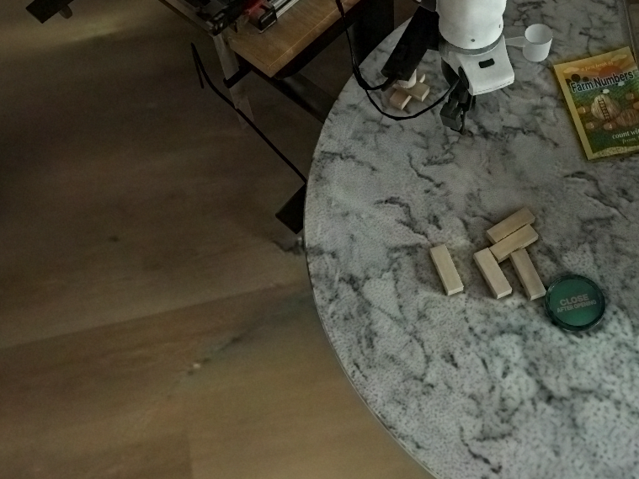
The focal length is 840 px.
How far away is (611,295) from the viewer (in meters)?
1.22

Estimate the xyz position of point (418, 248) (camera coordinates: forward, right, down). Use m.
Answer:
(1.284, 0.152, 0.014)

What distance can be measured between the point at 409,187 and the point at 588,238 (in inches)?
11.25

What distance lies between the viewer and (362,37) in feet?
5.67

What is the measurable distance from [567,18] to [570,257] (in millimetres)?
469

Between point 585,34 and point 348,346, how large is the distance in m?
0.70

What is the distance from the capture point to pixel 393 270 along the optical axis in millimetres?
1272

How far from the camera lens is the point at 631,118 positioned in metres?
1.34

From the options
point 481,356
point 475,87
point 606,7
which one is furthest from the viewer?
point 606,7

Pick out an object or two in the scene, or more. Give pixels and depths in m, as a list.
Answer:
- wooden block (526, 219): 1.270 m

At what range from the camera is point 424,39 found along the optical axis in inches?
46.60

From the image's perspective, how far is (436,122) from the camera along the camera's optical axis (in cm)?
138.4

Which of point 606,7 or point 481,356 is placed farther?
point 606,7

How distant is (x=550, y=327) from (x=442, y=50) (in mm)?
424

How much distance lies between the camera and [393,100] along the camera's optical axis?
1394mm

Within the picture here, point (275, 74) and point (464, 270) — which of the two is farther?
point (275, 74)

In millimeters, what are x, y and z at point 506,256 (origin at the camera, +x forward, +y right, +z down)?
(1252, 280, 25)

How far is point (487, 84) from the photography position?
111.6cm
